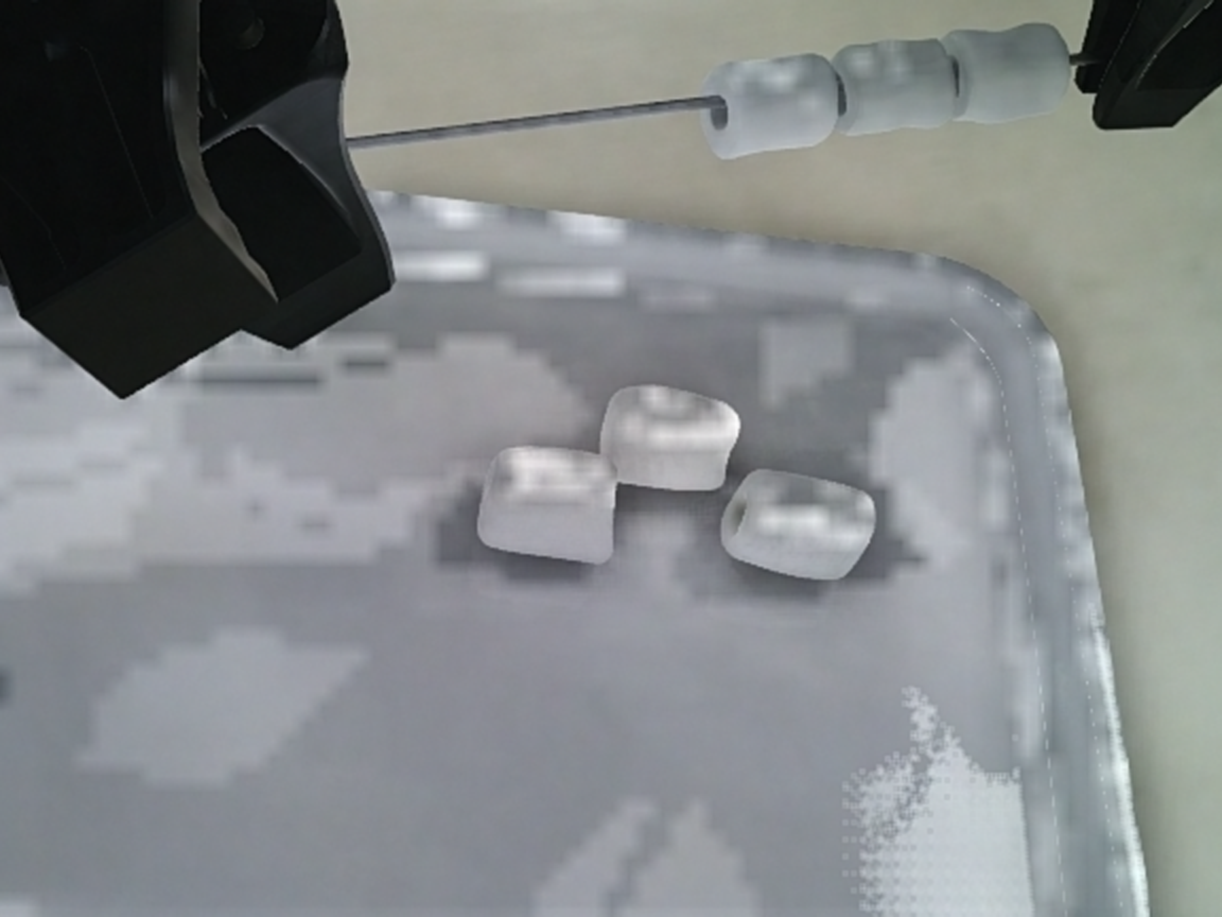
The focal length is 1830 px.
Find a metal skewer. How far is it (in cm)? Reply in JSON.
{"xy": [531, 124], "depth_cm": 36.4}
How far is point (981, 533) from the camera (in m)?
0.387
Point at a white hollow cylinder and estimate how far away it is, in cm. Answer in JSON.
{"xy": [1027, 62], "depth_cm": 38.1}
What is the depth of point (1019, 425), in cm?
40.1
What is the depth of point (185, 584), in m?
0.361
